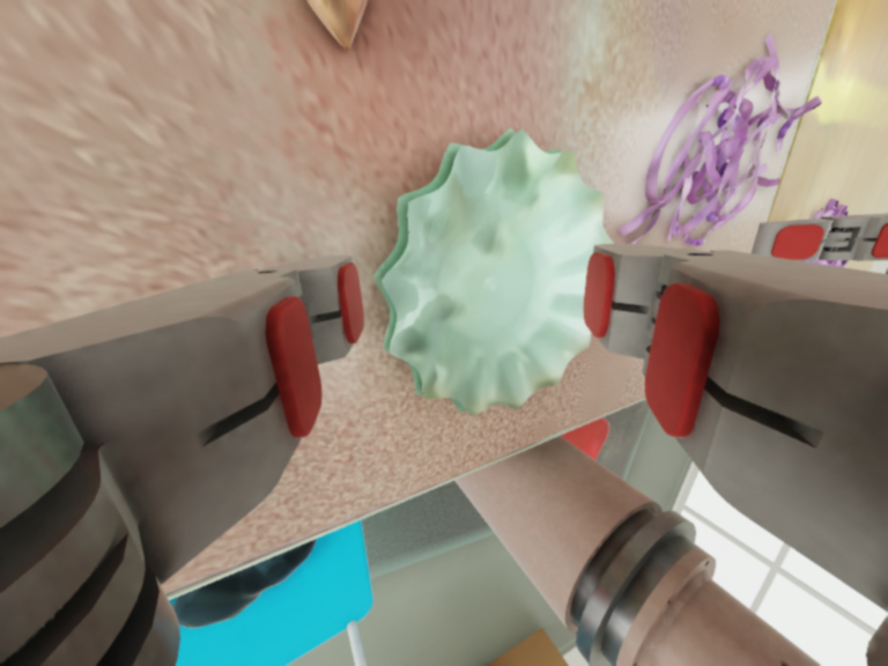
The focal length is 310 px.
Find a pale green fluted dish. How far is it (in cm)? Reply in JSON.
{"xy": [494, 263], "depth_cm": 24.3}
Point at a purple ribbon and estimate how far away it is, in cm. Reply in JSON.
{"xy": [726, 146], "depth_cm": 32.5}
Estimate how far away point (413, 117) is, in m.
0.191
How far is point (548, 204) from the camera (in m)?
0.230
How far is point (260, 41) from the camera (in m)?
0.149
